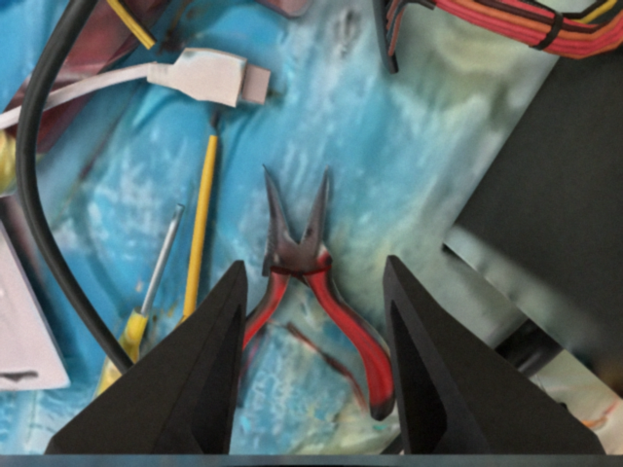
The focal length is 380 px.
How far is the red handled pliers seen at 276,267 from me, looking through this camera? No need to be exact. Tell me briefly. The red handled pliers seen at 276,267 appears at a camera distance of 18 centimetres.
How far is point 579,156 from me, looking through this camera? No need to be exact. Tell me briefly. Point 579,156 appears at a camera distance of 12 centimetres.
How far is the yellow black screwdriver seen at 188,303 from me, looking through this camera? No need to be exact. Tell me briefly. The yellow black screwdriver seen at 188,303 appears at a camera distance of 18 centimetres.
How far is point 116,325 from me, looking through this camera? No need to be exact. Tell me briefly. Point 116,325 appears at a camera distance of 20 centimetres.
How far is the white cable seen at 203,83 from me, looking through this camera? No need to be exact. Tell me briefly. The white cable seen at 203,83 appears at a camera distance of 16 centimetres.
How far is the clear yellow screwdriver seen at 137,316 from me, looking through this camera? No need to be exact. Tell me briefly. The clear yellow screwdriver seen at 137,316 appears at a camera distance of 18 centimetres.
